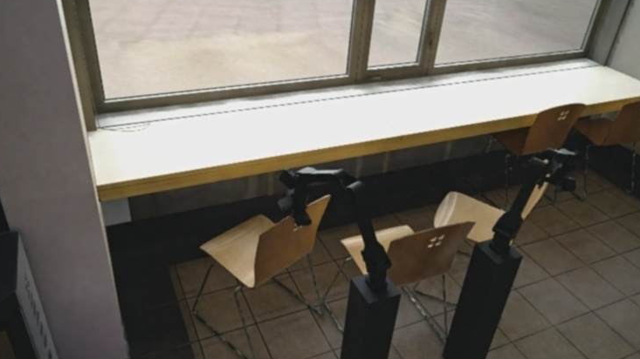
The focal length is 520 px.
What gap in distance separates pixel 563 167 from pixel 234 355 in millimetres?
1748

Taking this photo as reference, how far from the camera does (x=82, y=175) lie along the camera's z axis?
5.682 ft

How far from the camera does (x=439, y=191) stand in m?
3.886

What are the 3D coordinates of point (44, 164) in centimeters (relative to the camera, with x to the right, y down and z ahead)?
(-88.1, -4.9, 165.8)

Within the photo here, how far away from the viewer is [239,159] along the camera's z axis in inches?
104.85

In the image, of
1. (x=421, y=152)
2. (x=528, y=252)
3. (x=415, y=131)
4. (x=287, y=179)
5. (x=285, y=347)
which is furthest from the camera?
(x=421, y=152)

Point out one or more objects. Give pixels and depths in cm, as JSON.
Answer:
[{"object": "wooden chair", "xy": [248, 257], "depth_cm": 247.1}]

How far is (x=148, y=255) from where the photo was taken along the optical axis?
3.080 m

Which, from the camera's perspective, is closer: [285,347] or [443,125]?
[285,347]

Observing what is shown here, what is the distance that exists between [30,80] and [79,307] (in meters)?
0.927

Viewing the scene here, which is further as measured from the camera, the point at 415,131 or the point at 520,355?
the point at 415,131

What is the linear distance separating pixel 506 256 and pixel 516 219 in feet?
0.572

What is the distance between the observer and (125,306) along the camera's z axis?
8.992 feet

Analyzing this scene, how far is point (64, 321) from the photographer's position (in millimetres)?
2012

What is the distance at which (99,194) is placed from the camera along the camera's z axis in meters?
2.408

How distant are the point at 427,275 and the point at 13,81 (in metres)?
1.791

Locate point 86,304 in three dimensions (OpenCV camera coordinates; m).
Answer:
(-0.903, 0.485, 2.013)

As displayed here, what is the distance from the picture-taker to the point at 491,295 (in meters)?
2.219
